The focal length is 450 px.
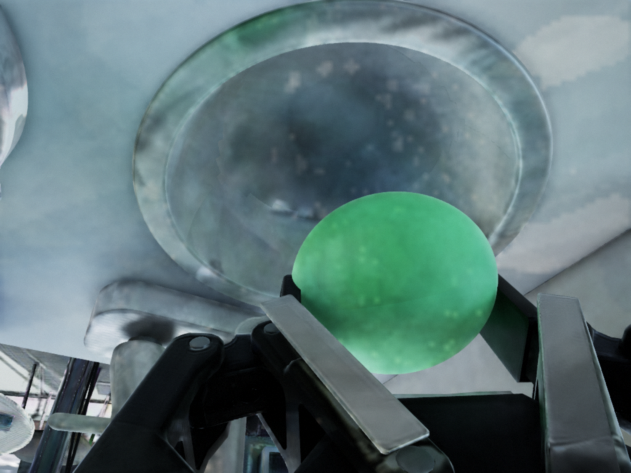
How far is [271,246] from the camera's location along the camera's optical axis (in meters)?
0.249

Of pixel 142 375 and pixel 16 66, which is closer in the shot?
pixel 16 66

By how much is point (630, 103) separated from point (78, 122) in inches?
7.53

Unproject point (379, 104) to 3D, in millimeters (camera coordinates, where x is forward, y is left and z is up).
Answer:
(225, -32, 66)

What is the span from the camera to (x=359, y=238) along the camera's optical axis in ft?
0.449

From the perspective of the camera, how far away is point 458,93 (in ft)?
0.631

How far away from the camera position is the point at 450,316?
0.133 m

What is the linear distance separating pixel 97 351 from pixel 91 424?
0.047 meters

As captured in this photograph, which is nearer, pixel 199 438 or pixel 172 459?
pixel 172 459

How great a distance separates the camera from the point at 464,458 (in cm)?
7.9

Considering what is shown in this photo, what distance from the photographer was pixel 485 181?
208 mm

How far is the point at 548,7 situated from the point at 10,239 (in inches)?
8.79

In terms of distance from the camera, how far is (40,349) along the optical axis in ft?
0.895

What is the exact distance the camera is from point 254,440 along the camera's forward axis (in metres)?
1.493

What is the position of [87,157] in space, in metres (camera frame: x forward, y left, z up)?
(0.167, 0.084, 0.029)

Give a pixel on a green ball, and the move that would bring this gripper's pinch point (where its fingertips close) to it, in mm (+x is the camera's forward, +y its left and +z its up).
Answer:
[438,295], offset (-41, -9, 3)

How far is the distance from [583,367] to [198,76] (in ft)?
0.422

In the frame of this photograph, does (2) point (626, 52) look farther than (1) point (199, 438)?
Yes
